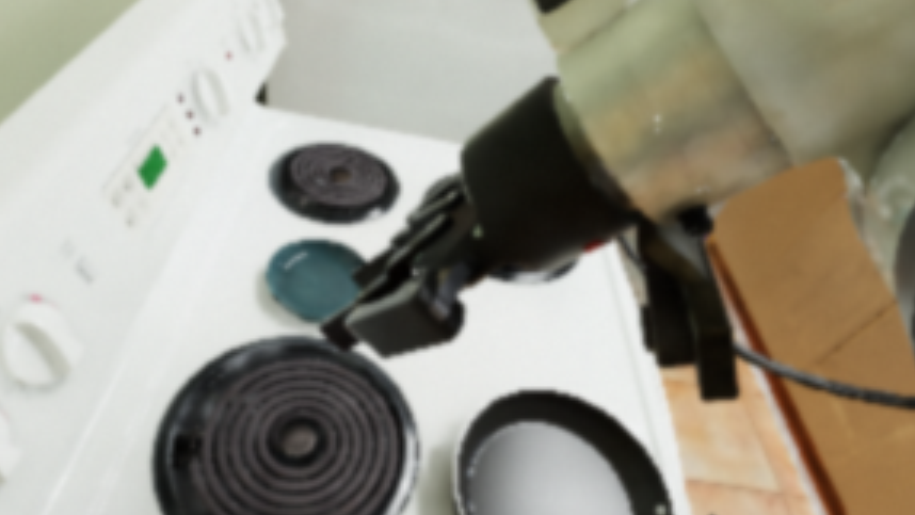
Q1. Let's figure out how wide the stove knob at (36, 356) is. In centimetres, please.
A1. The stove knob at (36, 356): about 4.8 centimetres.

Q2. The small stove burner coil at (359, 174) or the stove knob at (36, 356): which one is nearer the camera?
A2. The stove knob sits closer.

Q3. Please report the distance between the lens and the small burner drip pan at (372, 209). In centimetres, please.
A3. About 76.9 centimetres.

